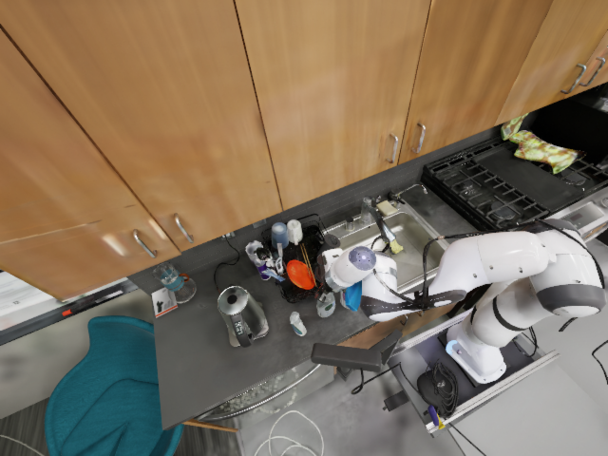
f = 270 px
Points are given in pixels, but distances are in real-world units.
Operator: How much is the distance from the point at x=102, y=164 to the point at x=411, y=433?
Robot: 1968 mm.
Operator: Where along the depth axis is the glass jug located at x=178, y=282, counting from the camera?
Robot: 1201 mm.
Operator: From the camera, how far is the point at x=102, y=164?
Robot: 570 mm.
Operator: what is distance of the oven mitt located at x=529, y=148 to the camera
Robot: 1539 mm.
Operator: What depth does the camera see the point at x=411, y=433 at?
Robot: 1571 mm.
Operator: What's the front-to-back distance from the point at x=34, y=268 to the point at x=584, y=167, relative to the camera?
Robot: 774 mm.
